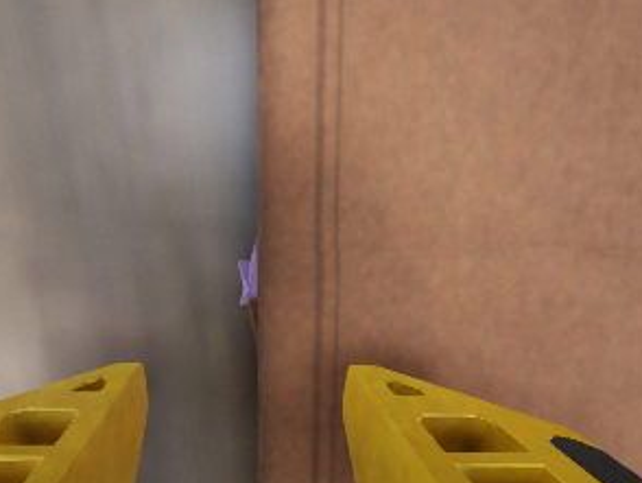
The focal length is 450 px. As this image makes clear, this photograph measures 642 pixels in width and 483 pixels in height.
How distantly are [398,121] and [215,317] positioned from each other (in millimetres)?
68

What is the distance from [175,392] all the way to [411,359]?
65 millimetres

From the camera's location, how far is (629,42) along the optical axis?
11.6cm

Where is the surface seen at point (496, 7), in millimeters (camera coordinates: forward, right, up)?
(111, 37, 51)

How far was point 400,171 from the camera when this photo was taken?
0.112 m

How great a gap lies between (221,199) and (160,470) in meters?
0.082

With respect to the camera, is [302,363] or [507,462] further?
[302,363]

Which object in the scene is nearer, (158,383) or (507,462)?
(507,462)

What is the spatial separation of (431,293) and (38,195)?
4.12 inches

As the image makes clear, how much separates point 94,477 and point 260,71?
8.9 cm

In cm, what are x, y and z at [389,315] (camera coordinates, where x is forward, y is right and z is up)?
(11.3, 1.5, -1.8)

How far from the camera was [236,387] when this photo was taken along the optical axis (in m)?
0.124

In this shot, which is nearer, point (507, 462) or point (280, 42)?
point (507, 462)

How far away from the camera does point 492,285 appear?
0.115 m

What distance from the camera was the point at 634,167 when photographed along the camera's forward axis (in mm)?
119

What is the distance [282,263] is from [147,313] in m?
0.042

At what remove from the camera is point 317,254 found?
0.110 m

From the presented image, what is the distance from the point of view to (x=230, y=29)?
11.2 centimetres

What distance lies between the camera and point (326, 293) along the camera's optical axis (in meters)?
0.110

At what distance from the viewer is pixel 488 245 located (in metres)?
0.116

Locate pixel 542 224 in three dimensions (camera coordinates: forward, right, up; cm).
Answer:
(11.7, 5.0, 0.4)
